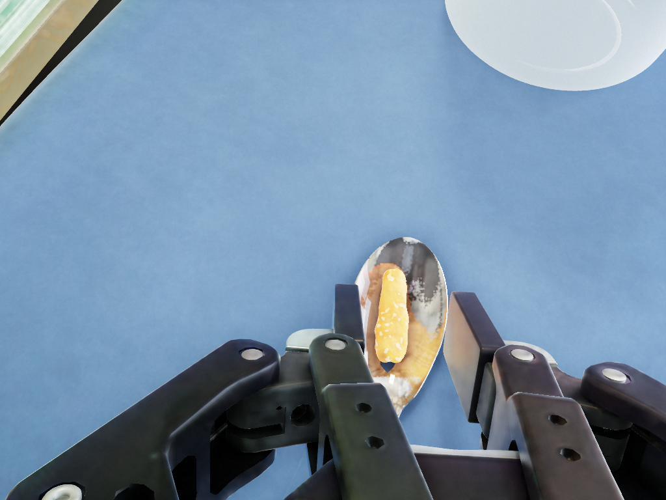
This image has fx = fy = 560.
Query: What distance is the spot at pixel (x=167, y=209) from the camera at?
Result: 0.209 m.
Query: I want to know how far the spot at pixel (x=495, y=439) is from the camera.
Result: 0.115 m.
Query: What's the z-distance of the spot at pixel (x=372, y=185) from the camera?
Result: 0.220 m.
